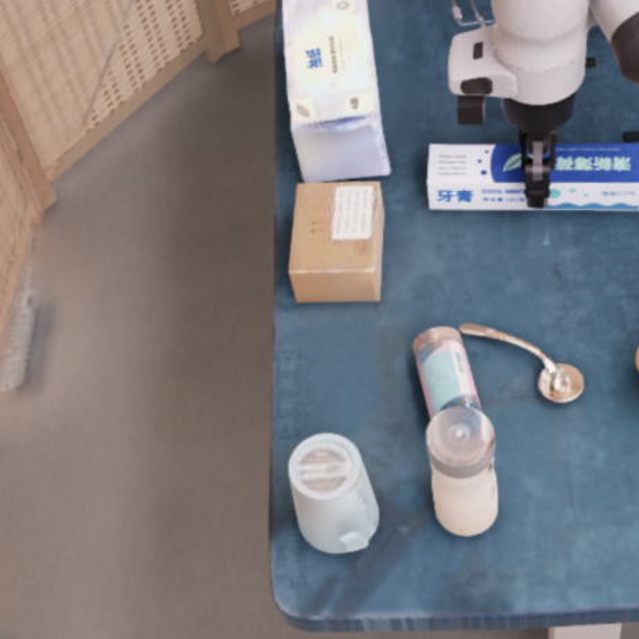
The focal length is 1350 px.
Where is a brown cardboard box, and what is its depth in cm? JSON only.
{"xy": [331, 231], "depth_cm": 140.0}
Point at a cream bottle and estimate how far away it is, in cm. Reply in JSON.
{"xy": [477, 499], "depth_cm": 119.4}
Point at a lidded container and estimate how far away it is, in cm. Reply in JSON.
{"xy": [317, 459], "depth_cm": 120.1}
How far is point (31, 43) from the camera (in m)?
2.303
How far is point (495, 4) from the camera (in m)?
1.224
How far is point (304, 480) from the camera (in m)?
1.191
